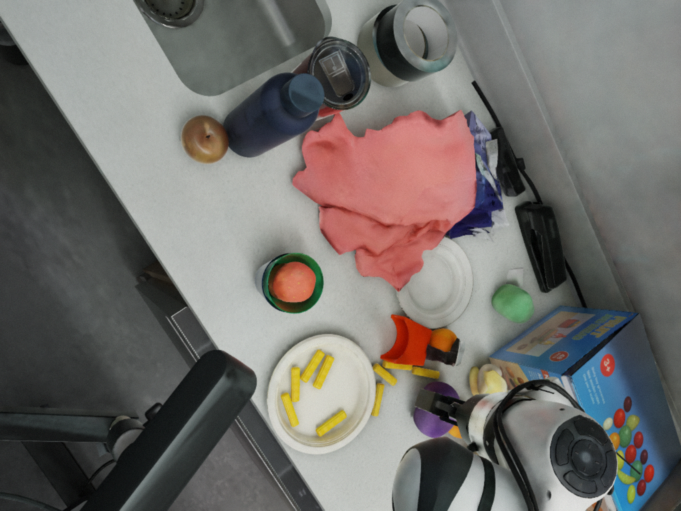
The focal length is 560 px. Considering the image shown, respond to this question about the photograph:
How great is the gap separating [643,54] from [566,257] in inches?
16.39

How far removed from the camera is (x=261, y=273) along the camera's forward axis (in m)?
0.760

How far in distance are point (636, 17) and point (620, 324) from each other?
47.2cm

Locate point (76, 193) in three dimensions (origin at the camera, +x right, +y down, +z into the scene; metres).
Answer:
(-0.705, -0.164, 1.499)

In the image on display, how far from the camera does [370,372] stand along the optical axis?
2.879ft

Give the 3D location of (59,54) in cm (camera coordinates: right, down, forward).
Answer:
(-35.2, -25.1, 70.4)

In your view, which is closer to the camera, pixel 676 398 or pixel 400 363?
pixel 400 363

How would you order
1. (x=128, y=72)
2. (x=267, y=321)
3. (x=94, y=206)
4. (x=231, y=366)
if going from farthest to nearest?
(x=94, y=206) > (x=267, y=321) > (x=128, y=72) > (x=231, y=366)

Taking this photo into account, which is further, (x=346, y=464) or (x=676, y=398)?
(x=676, y=398)

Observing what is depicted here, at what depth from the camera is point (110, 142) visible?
73.0 cm

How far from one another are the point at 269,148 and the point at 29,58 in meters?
0.309

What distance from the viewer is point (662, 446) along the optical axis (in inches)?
37.61

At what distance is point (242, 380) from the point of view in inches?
14.55

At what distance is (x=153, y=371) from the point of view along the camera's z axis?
5.217 feet

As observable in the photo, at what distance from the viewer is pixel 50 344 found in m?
1.474

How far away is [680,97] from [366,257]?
0.481 m

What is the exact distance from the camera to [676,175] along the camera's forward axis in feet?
2.668

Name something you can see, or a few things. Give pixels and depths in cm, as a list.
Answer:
- pink cloth (372, 197): 81.0 cm
- black elongated block (541, 253): 103.1 cm
- green plush toy (506, 295): 97.8 cm
